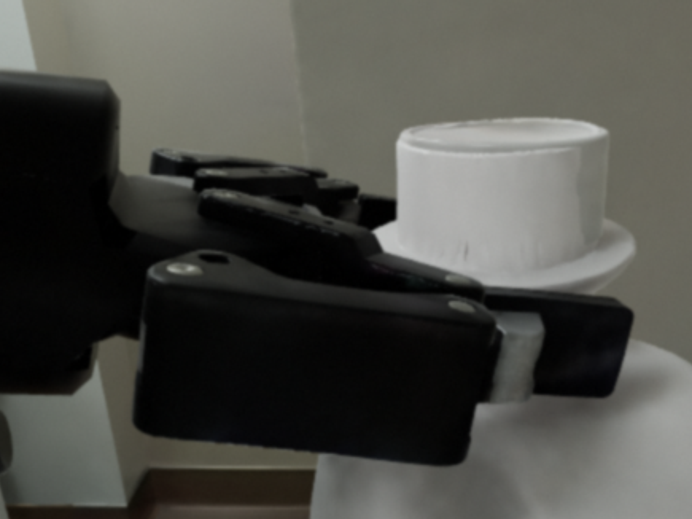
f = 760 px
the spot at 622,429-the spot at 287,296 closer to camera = spot at 287,296
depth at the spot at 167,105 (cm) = 194.8
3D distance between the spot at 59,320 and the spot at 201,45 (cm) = 184.7
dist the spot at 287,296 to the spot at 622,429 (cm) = 9.4
